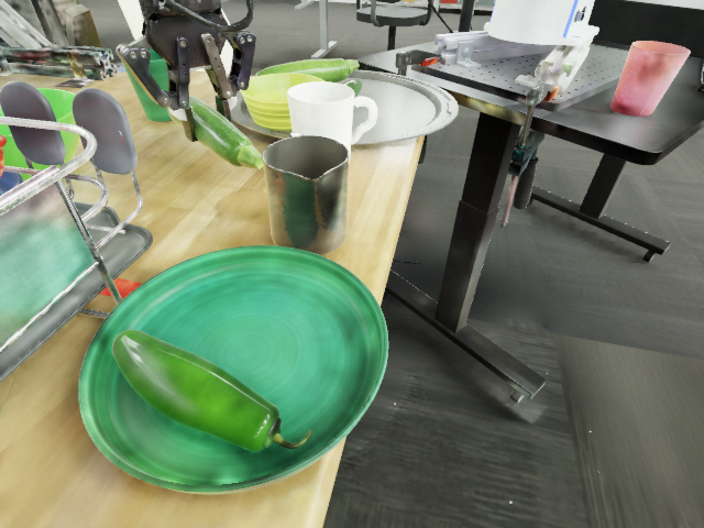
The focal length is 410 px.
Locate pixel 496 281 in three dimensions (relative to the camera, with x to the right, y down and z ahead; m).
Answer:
(0.520, 0.061, 1.465)

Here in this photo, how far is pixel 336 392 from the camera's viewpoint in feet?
0.827

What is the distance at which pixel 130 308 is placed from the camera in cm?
28.6

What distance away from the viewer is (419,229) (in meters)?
1.704

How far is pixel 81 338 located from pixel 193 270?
87mm

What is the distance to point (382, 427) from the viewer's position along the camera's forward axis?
3.397 ft

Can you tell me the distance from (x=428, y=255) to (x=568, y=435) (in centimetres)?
75.6

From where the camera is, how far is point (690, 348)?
1.245 meters

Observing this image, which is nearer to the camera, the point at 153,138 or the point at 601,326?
the point at 153,138

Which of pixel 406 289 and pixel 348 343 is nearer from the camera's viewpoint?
pixel 348 343

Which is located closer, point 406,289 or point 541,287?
point 406,289

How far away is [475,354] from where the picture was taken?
1118 mm

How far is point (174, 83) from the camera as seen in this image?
0.433m

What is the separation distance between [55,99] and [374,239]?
428 mm

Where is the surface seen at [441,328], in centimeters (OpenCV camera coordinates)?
(26.1, 18.7, 118.6)

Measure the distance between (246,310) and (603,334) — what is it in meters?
1.320

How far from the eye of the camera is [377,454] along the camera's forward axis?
982 millimetres
